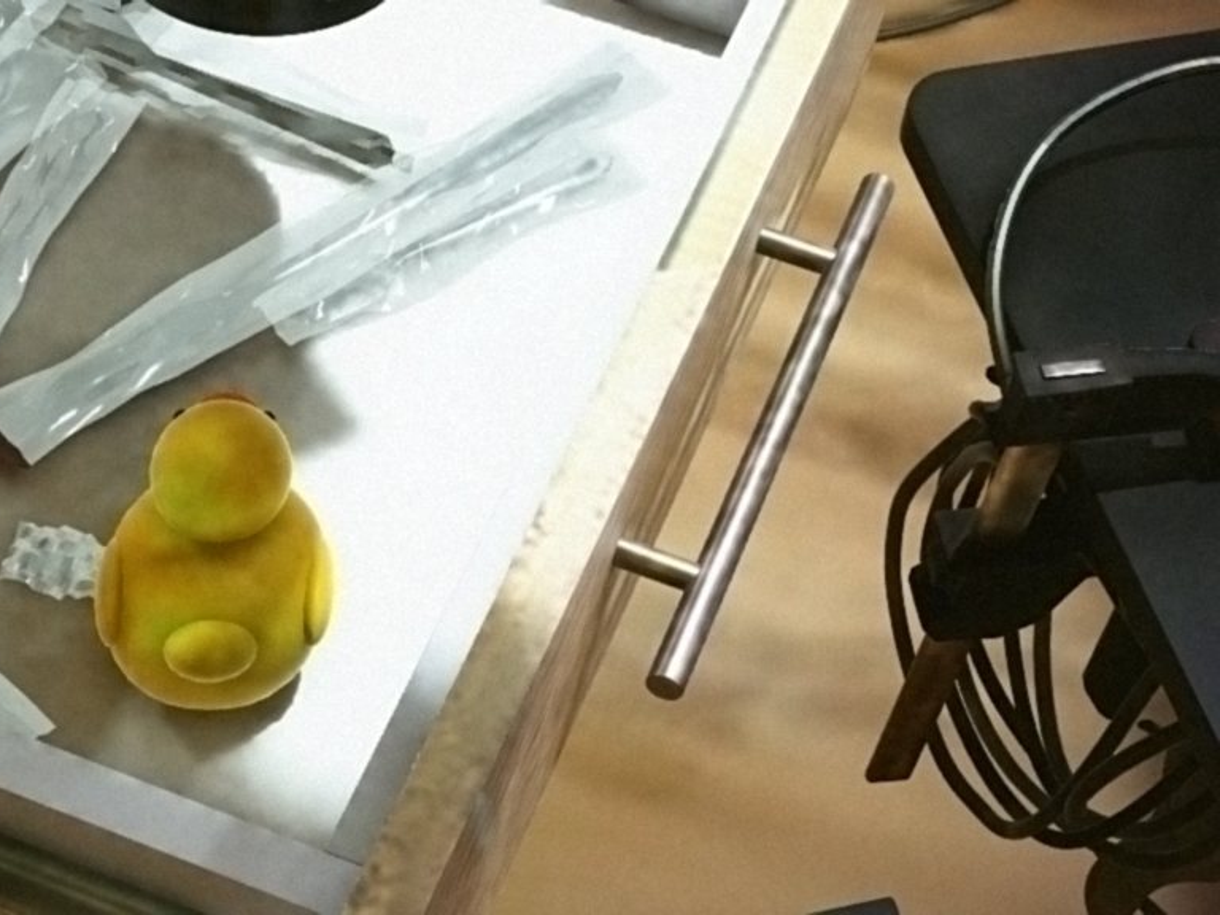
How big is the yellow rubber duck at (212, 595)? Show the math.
True span ≈ 7.7 cm
Edges: (161, 700), (287, 444)
Span in pixels = sqrt((287 - 161)^2 + (700 - 444)^2) = 285 px
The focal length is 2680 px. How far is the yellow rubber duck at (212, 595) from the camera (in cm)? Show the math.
Depth = focal length * true span / span in pixels = 2680 * 7.7 / 285 = 72.4 cm
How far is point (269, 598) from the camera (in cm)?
72.2
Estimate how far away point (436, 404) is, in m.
0.82
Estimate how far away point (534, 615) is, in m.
0.67
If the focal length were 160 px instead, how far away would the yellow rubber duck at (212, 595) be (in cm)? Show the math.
Depth = focal length * true span / span in pixels = 160 * 7.7 / 285 = 4.3 cm
